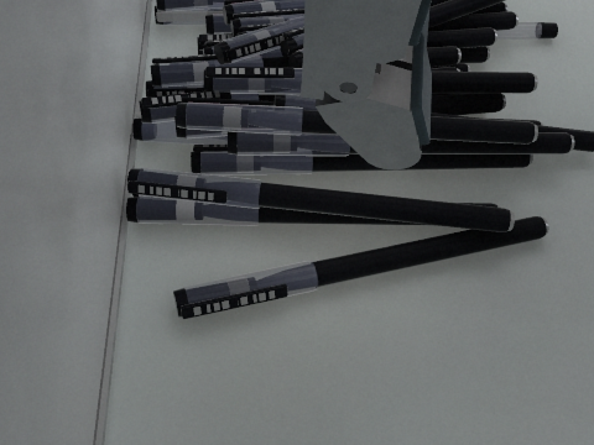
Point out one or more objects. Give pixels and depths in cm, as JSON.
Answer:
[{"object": "black pen", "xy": [411, 251], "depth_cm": 27.4}]

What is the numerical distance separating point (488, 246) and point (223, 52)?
146 mm

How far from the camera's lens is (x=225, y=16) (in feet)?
1.23

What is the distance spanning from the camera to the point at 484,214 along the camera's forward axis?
0.904 ft

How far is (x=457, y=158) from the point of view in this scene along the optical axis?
1.031ft

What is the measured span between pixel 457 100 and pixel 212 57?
11.3cm

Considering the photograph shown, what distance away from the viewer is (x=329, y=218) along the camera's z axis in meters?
0.29

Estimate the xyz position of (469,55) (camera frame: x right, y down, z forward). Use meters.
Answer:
(0.090, -0.087, 0.373)

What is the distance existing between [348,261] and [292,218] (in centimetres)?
3.3

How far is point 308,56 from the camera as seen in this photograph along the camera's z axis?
148 millimetres

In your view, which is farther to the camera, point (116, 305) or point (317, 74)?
point (116, 305)

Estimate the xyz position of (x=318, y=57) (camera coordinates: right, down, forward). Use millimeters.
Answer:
(4, -34, 148)

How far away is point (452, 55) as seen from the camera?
13.92 inches

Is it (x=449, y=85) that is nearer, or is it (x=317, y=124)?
(x=317, y=124)

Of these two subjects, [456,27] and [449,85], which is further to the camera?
[456,27]

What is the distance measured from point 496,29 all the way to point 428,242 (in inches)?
6.38

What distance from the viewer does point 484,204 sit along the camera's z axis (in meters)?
0.29

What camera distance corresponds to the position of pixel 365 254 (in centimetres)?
27.2
